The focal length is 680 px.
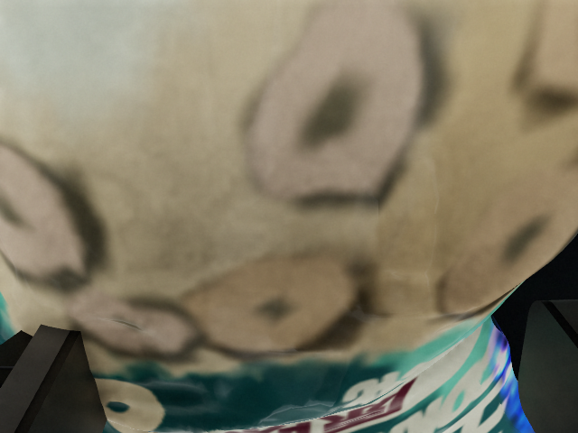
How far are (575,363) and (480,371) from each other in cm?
3.4

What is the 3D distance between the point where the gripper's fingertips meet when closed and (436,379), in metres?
0.023

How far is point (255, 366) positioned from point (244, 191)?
0.033 meters

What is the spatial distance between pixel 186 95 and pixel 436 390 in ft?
0.250

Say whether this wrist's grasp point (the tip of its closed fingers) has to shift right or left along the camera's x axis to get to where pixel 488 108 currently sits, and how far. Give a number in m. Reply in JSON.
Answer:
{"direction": "right", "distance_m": 0.018}

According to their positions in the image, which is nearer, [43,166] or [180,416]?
[43,166]

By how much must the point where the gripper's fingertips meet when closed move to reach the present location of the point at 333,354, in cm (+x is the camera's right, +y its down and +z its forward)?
(0.2, -0.1, -1.9)

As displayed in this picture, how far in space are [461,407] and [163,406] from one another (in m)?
0.058

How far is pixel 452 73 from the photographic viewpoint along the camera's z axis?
0.248 feet

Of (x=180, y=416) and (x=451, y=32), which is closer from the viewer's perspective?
(x=451, y=32)

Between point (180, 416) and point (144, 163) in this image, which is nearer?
point (144, 163)

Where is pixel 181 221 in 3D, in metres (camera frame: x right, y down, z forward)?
(-0.013, 0.001, 0.084)

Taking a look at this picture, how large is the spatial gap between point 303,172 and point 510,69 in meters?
0.026

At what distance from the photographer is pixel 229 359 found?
0.101 m

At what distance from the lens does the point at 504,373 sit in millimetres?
139

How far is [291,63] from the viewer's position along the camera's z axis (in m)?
0.074

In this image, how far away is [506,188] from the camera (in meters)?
0.085

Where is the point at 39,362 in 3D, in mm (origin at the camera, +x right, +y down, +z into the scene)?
(-35, 20, 94)

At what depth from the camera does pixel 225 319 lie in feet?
0.307

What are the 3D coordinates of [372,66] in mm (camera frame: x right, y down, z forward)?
(9, -17, 76)

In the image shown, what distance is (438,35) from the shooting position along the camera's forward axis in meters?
0.075

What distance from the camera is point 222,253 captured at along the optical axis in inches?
3.39

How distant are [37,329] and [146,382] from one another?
0.061 ft

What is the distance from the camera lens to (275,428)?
0.115 metres
